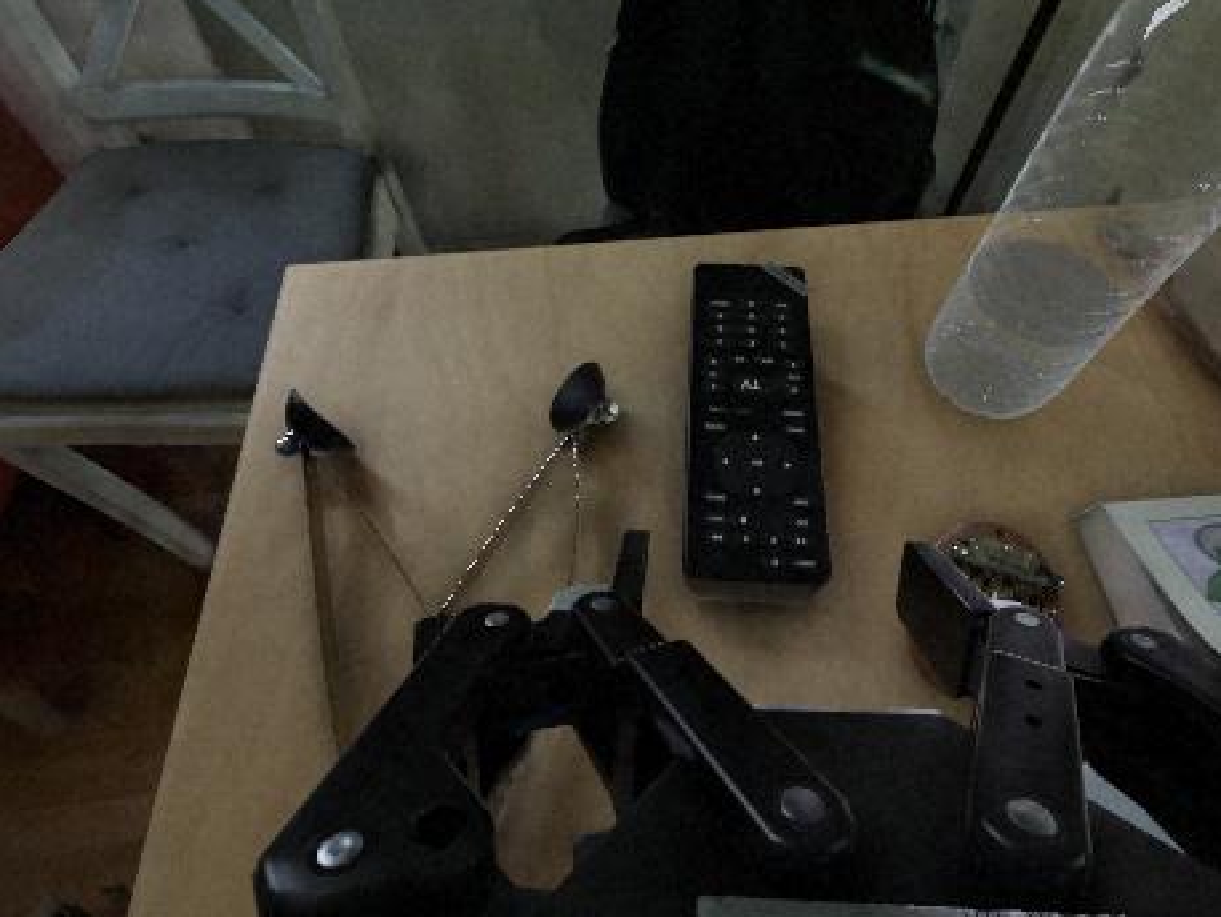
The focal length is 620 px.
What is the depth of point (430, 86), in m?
0.950
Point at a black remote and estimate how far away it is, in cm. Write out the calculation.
Location: (769, 403)
Endpoints: (685, 433), (821, 433)
Apparent size = 821 − 685 = 136 px
Actual size ≈ 5.6 cm
Distance = focal length × actual size / apparent size = 620 × 5.6 / 136 = 25.5 cm
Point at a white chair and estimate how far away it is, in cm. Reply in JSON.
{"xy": [171, 358], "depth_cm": 61.8}
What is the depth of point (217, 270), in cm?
67.7
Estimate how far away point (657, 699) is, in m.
0.085
